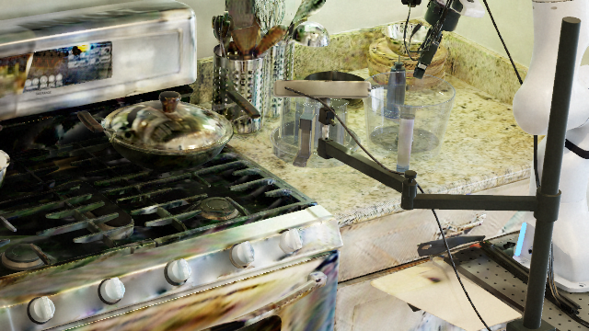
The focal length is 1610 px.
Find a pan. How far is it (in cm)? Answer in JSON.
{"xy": [178, 161], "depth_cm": 327.5}
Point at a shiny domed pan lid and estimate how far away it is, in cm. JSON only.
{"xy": [189, 127], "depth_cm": 331.0}
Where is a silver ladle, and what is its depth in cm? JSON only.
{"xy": [321, 38], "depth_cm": 357.2}
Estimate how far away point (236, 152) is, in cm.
346.1
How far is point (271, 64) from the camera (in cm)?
363.9
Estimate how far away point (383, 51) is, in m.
3.934
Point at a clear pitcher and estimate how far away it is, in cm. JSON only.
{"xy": [419, 108], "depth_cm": 344.0}
